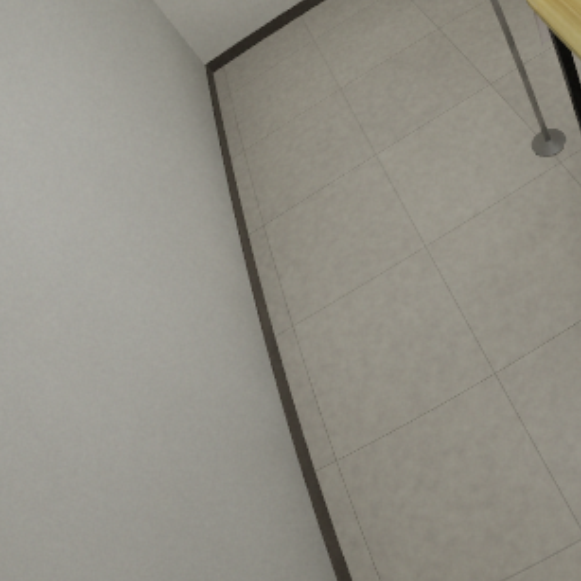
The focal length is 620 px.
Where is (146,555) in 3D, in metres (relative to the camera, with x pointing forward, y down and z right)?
(1.169, 0.534, -0.302)

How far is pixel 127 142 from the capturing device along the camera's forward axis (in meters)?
2.165

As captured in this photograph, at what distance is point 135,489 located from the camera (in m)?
1.264

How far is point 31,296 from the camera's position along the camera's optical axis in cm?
129.2

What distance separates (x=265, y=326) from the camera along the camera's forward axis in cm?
243.8

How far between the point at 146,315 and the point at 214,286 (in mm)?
550

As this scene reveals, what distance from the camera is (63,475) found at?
43.36 inches

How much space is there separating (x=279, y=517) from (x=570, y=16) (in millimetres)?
1611

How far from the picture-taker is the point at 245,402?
195.0cm

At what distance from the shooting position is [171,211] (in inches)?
87.75

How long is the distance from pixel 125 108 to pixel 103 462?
4.967ft

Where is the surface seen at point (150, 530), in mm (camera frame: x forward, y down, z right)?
(1225, 502, -302)

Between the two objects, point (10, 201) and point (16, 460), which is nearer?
point (16, 460)

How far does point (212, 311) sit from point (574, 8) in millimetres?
1481

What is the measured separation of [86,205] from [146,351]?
1.459 feet

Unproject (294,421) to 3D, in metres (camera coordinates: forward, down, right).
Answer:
(2.167, 0.458, 0.005)

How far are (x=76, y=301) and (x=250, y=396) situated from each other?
748 millimetres

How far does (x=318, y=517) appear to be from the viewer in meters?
1.889

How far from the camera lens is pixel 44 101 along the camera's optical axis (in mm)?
1730
